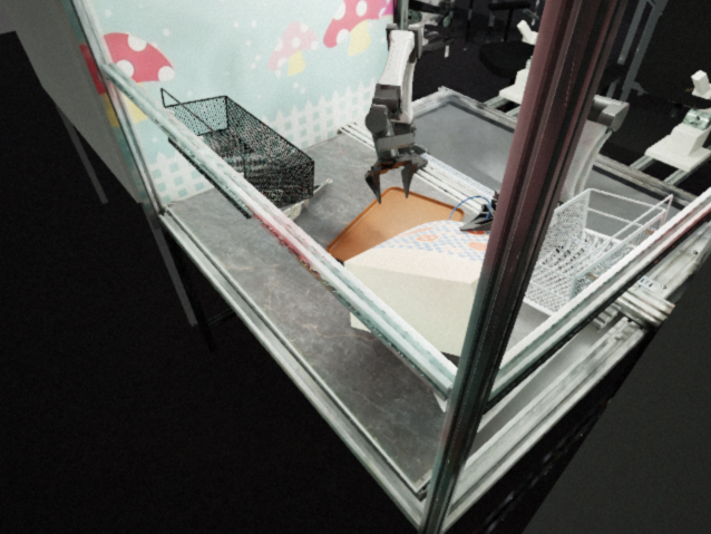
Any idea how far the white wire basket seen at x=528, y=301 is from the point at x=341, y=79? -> 125.4cm.
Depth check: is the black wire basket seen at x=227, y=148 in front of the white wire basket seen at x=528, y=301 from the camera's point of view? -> No.
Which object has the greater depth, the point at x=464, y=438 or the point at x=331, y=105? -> The point at x=331, y=105.
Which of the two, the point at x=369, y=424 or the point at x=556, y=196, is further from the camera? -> The point at x=369, y=424.
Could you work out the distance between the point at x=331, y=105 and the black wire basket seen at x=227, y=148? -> 77.1cm.
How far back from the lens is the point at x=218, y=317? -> 196.1cm.
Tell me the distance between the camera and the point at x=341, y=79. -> 171.9cm.
